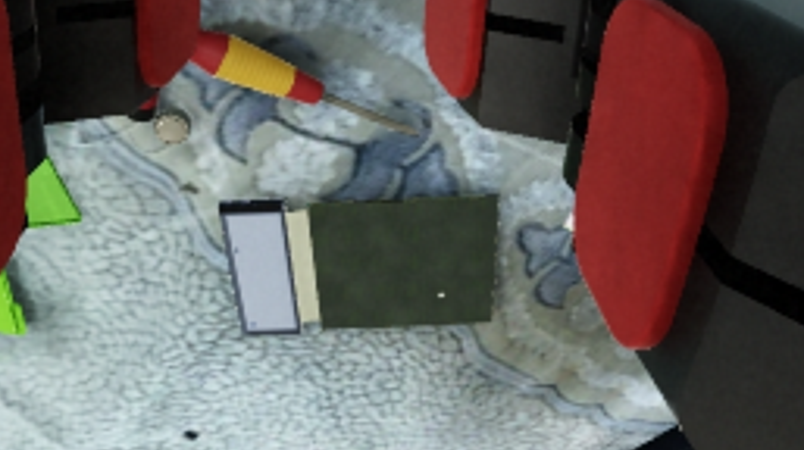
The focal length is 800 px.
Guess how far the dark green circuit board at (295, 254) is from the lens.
About 10.8 inches.
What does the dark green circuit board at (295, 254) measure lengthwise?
Looks like 3.7 inches.
